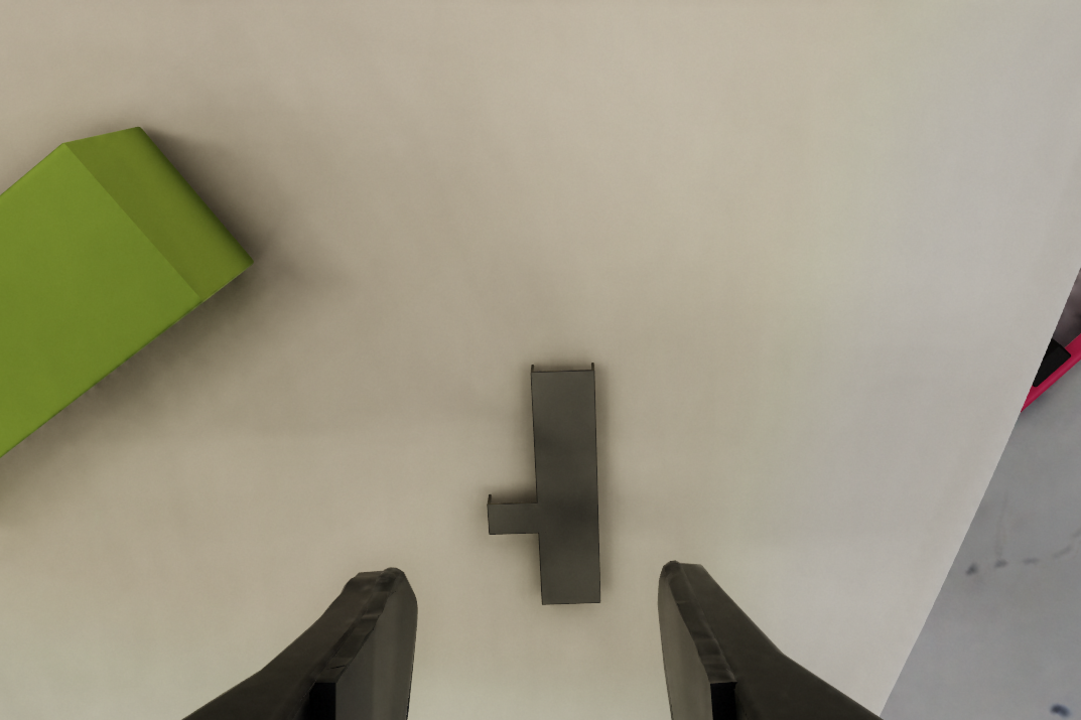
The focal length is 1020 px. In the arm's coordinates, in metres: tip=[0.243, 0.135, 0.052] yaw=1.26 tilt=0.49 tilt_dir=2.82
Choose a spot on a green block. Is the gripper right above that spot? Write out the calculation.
Green block: at (95, 287)
Where the gripper would land: (540, 461)
Gap right in the picture: about -0.058 m
Gap up in the picture: about 0.038 m
Picture right, in the arm's axes = (cos(yaw), sin(yaw)) = (cos(1.26), sin(1.26)) = (0.306, 0.952)
Picture up, in the arm's axes = (-sin(yaw), cos(yaw)) = (-0.952, 0.306)
Move = gap right * picture right + gap up * picture up = -0.058 * (0.306, 0.952) + 0.038 * (-0.952, 0.306) = (-0.054, -0.044) m
Target = tip + move = (0.243, 0.135) + (-0.054, -0.044) = (0.189, 0.091) m
Length of the move = sqrt((-0.054)^2 + (-0.044)^2) = 0.070 m
Lined up (within 0.02 m)? 0.070 >= 0.02, so no
